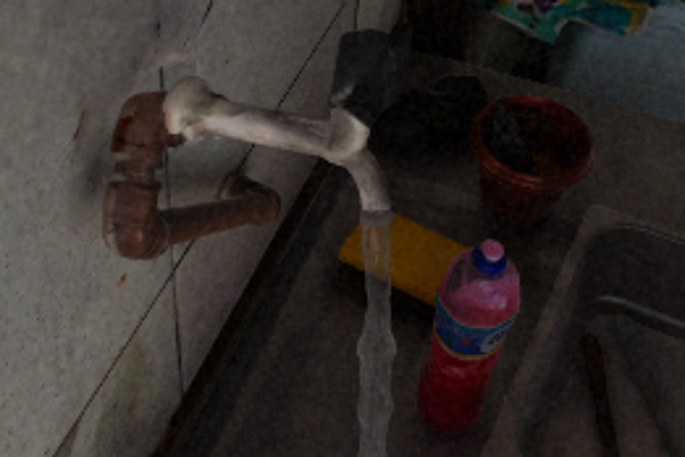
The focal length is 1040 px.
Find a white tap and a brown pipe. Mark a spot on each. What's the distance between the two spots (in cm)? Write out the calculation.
White tap: pixel (347, 127), depth ≈ 48.5 cm
Brown pipe: pixel (135, 227), depth ≈ 52.3 cm
Gap across the image ≈ 11.6 cm
Depth gap = 52.3 - 48.5 = 3.8 cm
Straight-line distance = √(gap across the image² + depth gap²) = √(11.6² + 3.8²) = 12.2 cm
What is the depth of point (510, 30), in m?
1.550
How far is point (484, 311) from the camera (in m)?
0.789
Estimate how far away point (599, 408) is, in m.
0.942
